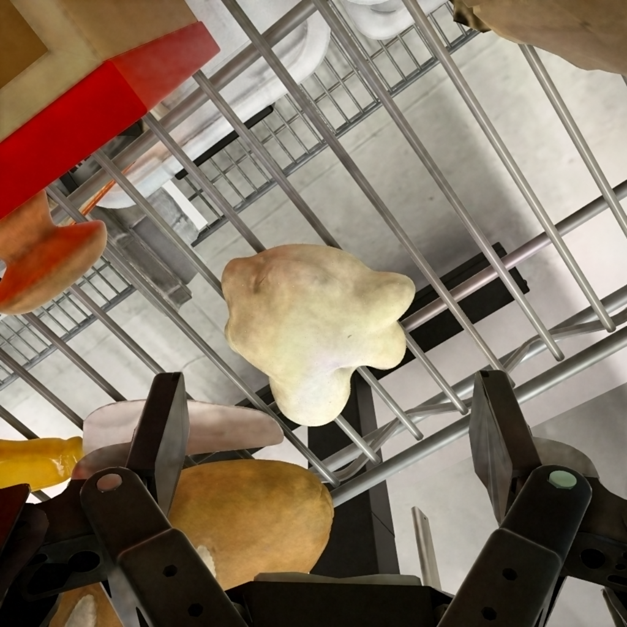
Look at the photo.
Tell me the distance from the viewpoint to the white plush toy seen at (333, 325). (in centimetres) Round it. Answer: 19
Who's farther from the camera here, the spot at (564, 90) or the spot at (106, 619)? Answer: spot at (564, 90)
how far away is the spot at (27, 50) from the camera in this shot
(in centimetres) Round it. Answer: 17
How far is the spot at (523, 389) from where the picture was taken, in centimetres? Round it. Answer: 23
